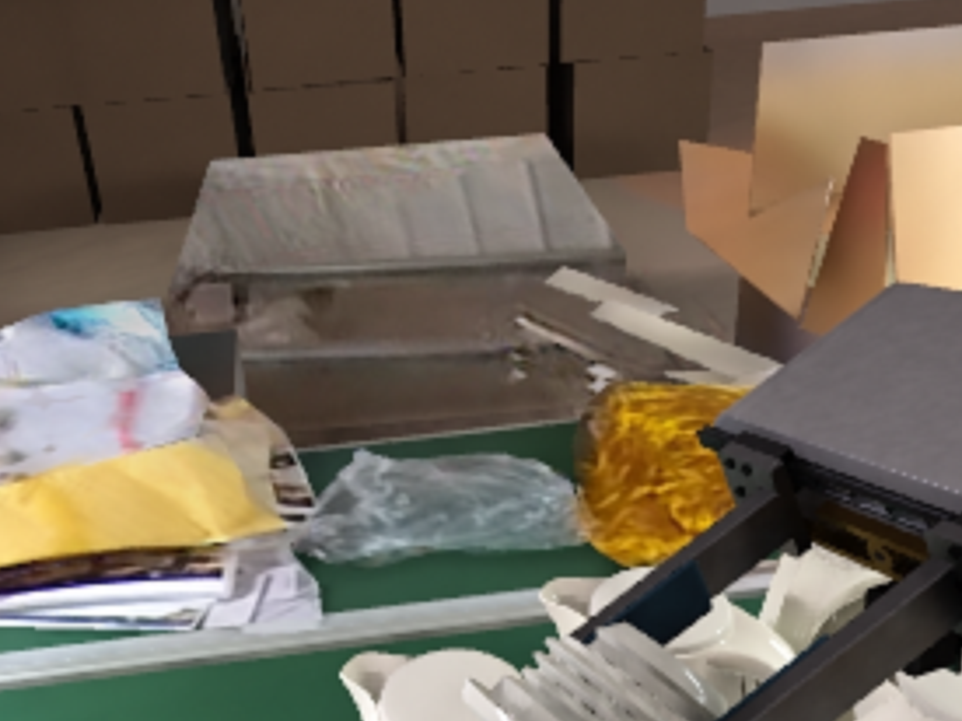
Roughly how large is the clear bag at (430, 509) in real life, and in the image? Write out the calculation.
True span ≈ 27.0 cm
Endpoints: (318, 509), (580, 509)
Span in the image = 580 − 318 = 262 px
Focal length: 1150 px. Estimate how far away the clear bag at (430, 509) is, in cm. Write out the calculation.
Depth = focal length × true span / span in the image = 1150 × 27.0 / 262 = 118.5 cm
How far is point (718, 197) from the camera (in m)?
1.852
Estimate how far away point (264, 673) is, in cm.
101.2
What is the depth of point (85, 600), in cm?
108.5
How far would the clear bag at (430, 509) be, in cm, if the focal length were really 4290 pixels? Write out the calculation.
Depth = focal length × true span / span in the image = 4290 × 27.0 / 262 = 442.1 cm
